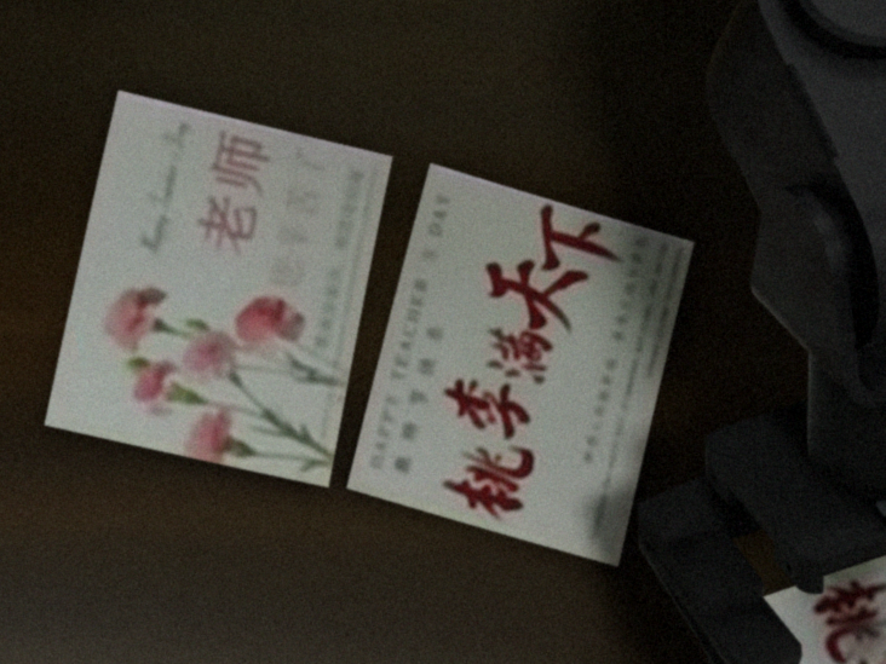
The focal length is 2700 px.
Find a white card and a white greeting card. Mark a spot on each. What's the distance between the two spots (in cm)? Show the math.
White card: pixel (252, 236), depth ≈ 85.5 cm
White greeting card: pixel (535, 309), depth ≈ 86.7 cm
Difference across the image ≈ 9.4 cm
Depth difference = 86.7 - 85.5 = 1.2 cm
Distance = √(difference across the image² + depth difference²) = √(9.4² + 1.2²) = 9.5 cm
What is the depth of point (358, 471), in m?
0.846
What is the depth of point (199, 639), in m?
0.833
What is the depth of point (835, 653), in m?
0.864
